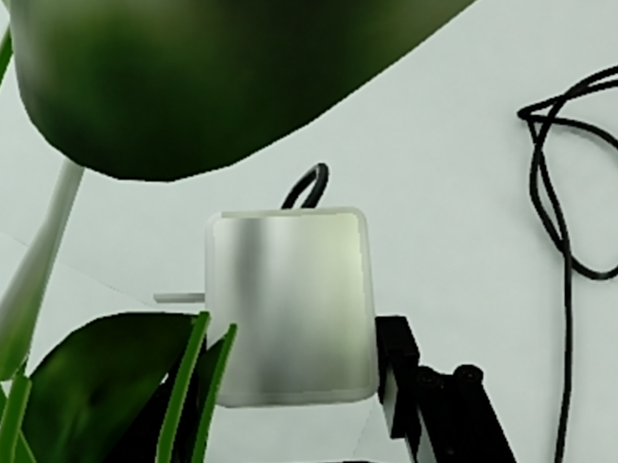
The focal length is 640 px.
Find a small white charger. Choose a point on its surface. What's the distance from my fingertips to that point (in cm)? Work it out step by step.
Where the fingertips would meet: at (290, 343), depth ≈ 16.8 cm
Small white charger: at (322, 288), depth ≈ 16.5 cm
Forward = object depth - fingertip depth = 16.5 - 16.8 = -0.3 cm
Right of the fingertips ≈ 0.8 cm
Down from the fingertips ≈ -1.6 cm
Total distance = √(forward² + right² + down²) = √((-0.3)² + 0.8² + (-1.6)²) = 1.8 cm
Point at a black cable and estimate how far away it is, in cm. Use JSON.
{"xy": [567, 380], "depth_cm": 28.1}
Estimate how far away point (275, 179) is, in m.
0.377
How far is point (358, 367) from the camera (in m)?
0.156
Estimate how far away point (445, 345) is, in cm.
31.1
